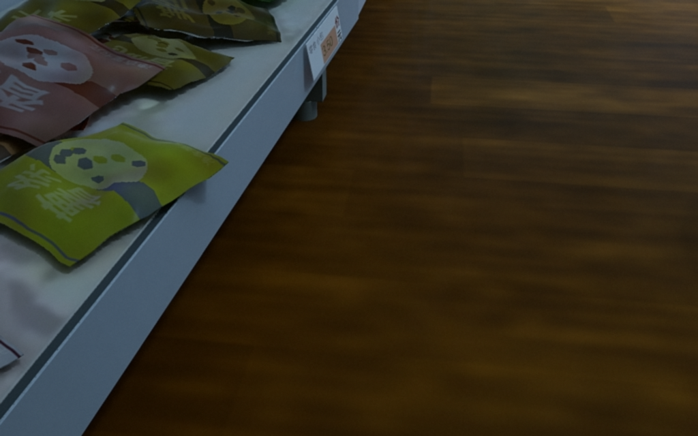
dist the point at column 557, row 415 to the red snack packet at pixel column 48, row 89?
[A] 0.155 meters
[B] 0.090 meters
[C] 0.267 meters
[D] 0.460 meters
[D]
Tell me the distance between the camera and the red snack packet at pixel column 48, row 89.
[A] 0.237 meters
[B] 0.862 meters
[C] 0.452 meters
[D] 1.645 meters
[C]
Which has the larger distance to the camera, the point at column 195, row 296 or the point at column 417, row 84?
[A] the point at column 417, row 84
[B] the point at column 195, row 296
[A]
Looking at this photo, what's the depth of the point at column 405, row 22?
[A] 0.609 meters
[B] 1.252 meters
[B]
what's the real distance the point at column 195, row 296 to the point at column 417, row 84
[A] 0.561 meters
[B] 0.142 meters
[C] 1.113 meters
[D] 0.282 meters
[A]
What is the direct line distance between the point at column 127, row 288 and the point at column 405, row 22?
[A] 1.034 meters
[B] 1.972 meters
[A]
How far from the camera would you say the point at column 127, row 288 is?
[A] 1.393 meters
[B] 0.168 meters
[C] 0.688 meters
[D] 0.340 meters
[D]
I'd like the distance from the camera to the point at column 204, row 396.
[A] 0.295 meters
[B] 0.518 meters
[C] 0.911 meters
[B]
